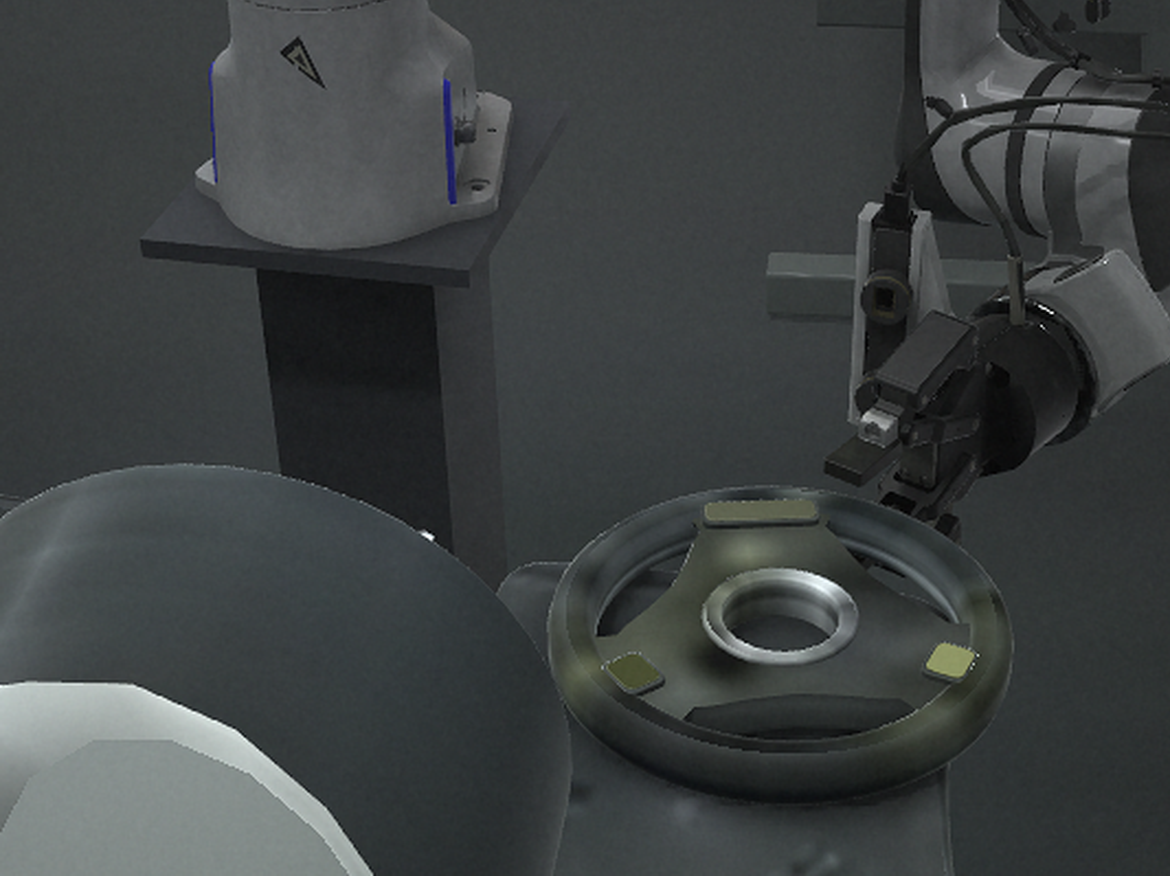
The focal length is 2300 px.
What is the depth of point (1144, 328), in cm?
118.1
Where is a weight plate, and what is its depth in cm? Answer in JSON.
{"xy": [721, 683], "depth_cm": 99.7}
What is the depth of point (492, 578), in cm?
159.9
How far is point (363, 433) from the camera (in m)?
1.457
